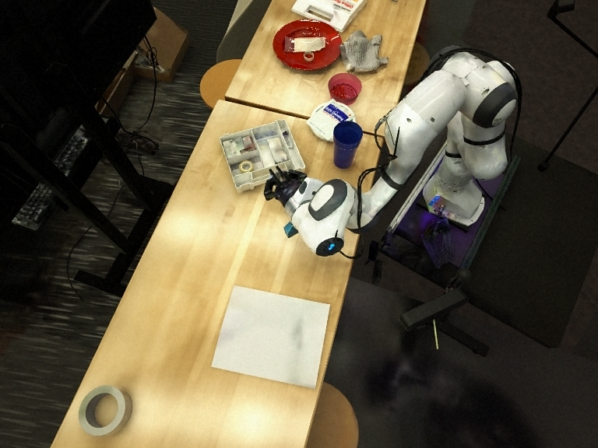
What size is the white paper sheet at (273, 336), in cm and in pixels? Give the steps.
Real size ≈ 28.0 cm
Opposite edges: (222, 326), (323, 346)
Size in pixels = √((323 - 222)² + (346 - 326)²) = 103 px
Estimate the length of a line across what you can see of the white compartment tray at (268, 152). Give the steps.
Real size ≈ 22.9 cm
Opposite edges: (228, 165), (294, 143)
Size in pixels = √((294 - 228)² + (165 - 143)²) = 70 px
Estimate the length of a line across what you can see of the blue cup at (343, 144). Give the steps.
Real size ≈ 7.5 cm
Opposite edges: (334, 144), (359, 144)
Size in pixels = 359 - 334 = 25 px
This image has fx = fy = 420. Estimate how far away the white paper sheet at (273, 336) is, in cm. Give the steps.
Depth = focal length × real size / size in pixels = 420 × 28.0 / 103 = 114.2 cm
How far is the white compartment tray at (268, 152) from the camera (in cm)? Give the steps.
Depth = focal length × real size / size in pixels = 420 × 22.9 / 70 = 137.4 cm
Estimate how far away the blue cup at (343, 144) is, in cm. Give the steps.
Depth = focal length × real size / size in pixels = 420 × 7.5 / 25 = 126.0 cm
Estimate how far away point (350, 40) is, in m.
1.52
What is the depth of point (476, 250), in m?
1.45
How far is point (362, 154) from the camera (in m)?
1.39
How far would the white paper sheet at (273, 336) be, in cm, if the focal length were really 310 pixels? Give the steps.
Depth = focal length × real size / size in pixels = 310 × 28.0 / 103 = 84.3 cm
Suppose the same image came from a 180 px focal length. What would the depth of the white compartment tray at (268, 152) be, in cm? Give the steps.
Depth = focal length × real size / size in pixels = 180 × 22.9 / 70 = 58.9 cm
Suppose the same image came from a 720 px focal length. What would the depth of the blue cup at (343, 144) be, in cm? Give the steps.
Depth = focal length × real size / size in pixels = 720 × 7.5 / 25 = 216.0 cm
